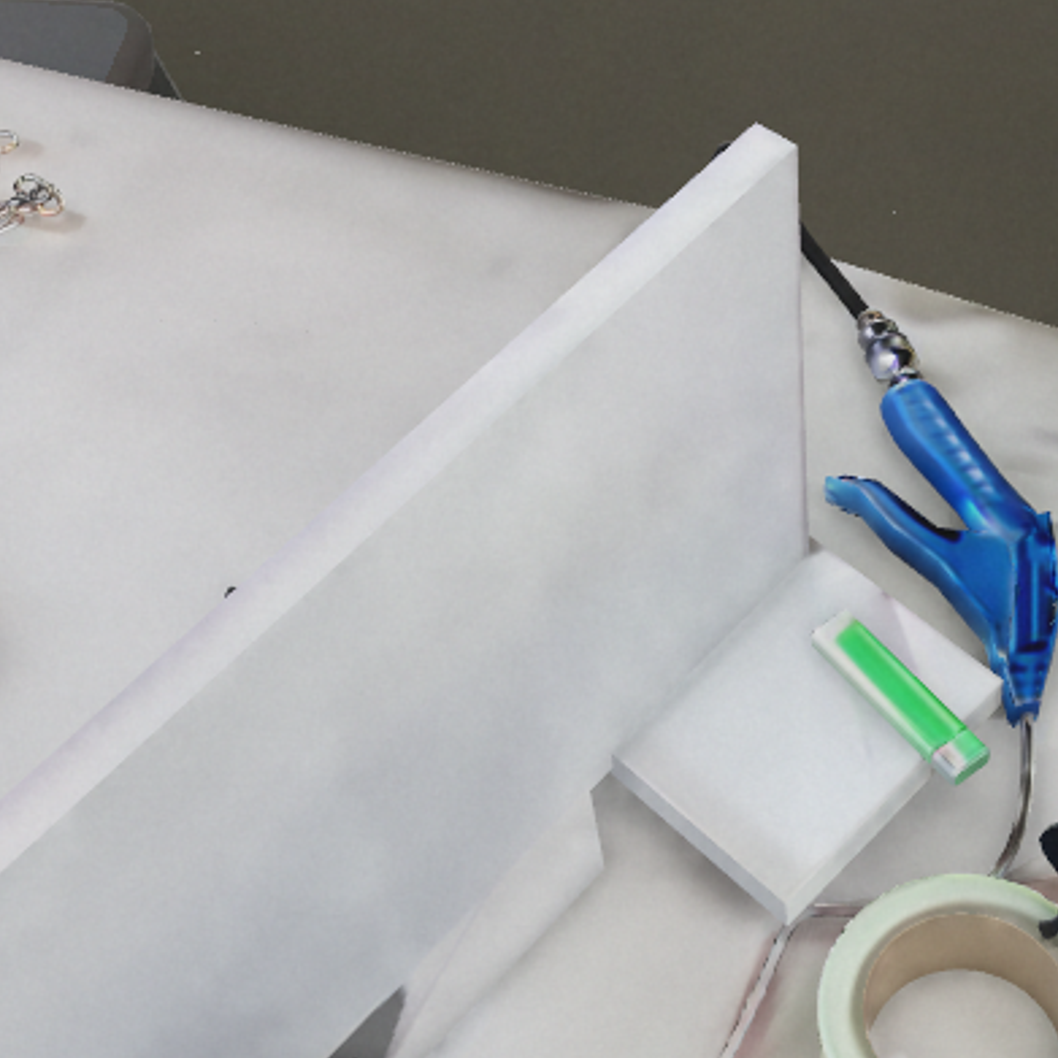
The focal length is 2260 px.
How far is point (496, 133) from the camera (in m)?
2.291
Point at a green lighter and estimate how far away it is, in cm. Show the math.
Location: (918, 729)
Endpoints: (825, 622), (973, 770)
Apparent size = √((973 - 825)² + (770 - 622)²) = 209 px
True size ≈ 8.7 cm
Depth = focal length · true size / apparent size = 2260 · 8.7 / 209 = 94.1 cm
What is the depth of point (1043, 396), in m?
1.092
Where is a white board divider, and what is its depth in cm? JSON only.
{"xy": [415, 626], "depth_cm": 73.6}
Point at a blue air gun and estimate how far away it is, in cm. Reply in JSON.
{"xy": [978, 566], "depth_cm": 100.8}
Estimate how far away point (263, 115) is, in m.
2.340
